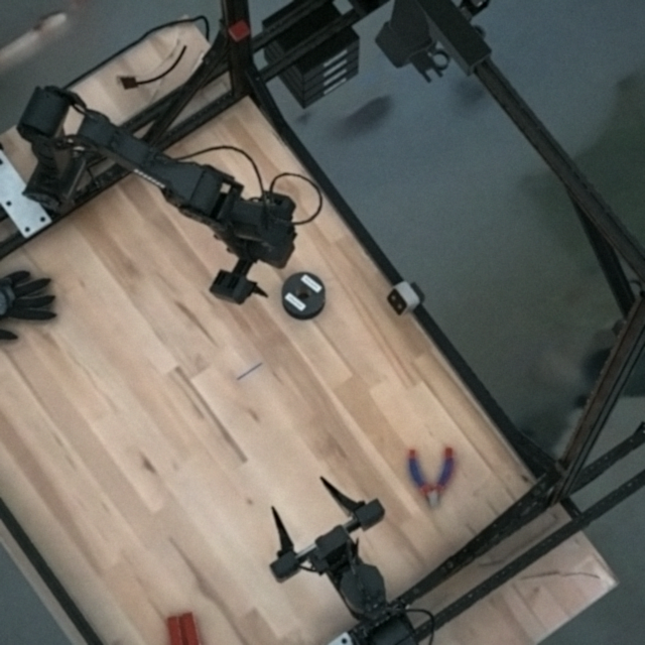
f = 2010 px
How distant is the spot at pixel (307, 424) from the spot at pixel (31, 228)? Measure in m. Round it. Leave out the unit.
0.6
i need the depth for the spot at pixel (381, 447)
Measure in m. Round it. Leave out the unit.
3.2
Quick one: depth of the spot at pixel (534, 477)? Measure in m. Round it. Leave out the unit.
3.1
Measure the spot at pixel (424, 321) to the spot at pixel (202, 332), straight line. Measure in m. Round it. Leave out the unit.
0.4
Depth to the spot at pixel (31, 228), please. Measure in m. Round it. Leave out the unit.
3.3
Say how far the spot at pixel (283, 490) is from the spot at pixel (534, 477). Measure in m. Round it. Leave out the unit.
0.4
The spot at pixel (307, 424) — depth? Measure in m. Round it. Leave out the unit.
3.2
